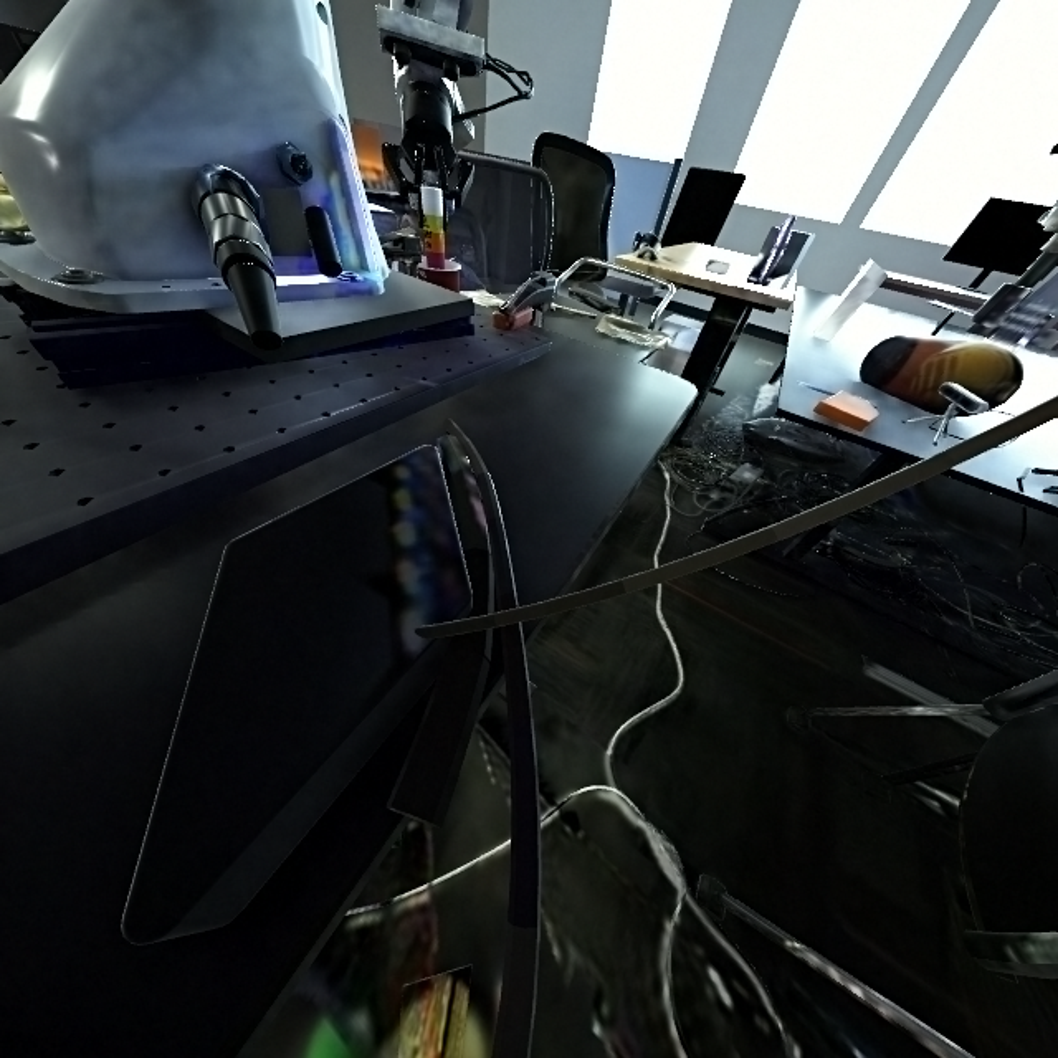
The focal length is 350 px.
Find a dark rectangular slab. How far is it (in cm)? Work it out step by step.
Position in the image: (306, 662)
Edges: (202, 628), (364, 763)
Size in pixels = √((364 − 202)² + (763 − 628)²) = 211 px
Actual size ≈ 5.7 cm
Distance from the camera = focal length × actual size ÷ size in pixels = 350 × 5.7 ÷ 211 = 9.5 cm
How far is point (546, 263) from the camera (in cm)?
145.6
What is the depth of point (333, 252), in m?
0.213
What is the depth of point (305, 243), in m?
0.211
